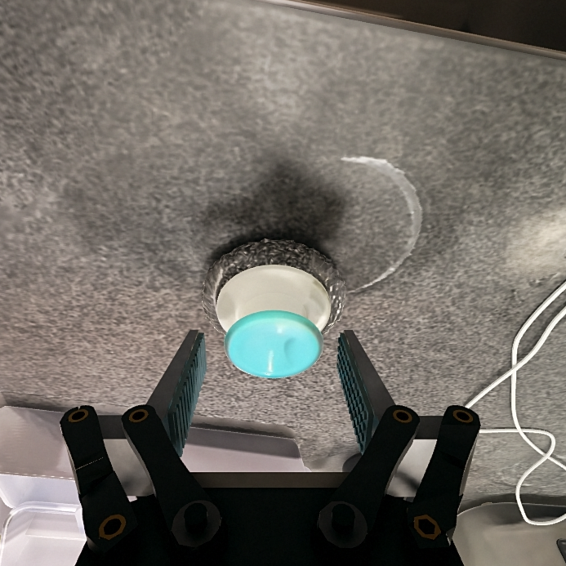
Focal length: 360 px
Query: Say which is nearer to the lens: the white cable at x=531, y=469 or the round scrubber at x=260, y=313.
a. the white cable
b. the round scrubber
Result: b. the round scrubber
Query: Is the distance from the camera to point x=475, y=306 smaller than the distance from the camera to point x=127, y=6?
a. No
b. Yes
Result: a. No
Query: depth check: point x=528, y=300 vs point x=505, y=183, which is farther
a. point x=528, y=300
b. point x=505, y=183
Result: a. point x=528, y=300
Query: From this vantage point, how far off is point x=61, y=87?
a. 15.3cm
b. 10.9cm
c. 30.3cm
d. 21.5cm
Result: a. 15.3cm
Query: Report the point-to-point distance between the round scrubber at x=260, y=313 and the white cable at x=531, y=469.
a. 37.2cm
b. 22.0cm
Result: a. 37.2cm
